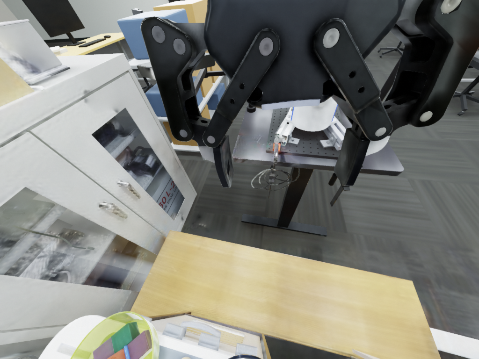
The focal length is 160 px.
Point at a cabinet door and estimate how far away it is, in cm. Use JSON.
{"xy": [92, 141], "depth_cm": 57.2}
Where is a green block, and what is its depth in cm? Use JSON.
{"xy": [133, 331], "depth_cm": 25.0}
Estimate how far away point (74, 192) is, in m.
0.535
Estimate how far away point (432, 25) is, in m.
0.062
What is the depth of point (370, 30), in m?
0.066
